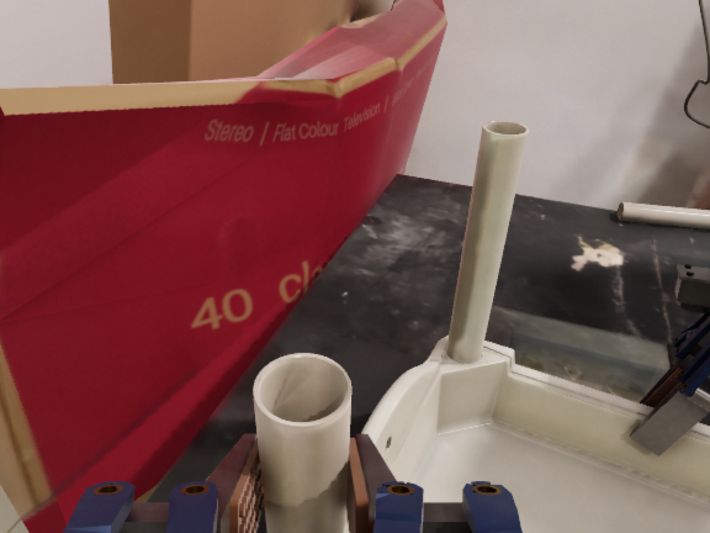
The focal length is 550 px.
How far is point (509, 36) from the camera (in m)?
1.145
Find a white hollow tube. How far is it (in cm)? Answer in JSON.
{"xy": [302, 416], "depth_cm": 17.1}
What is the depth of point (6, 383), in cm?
59.0
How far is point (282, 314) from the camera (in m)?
0.753
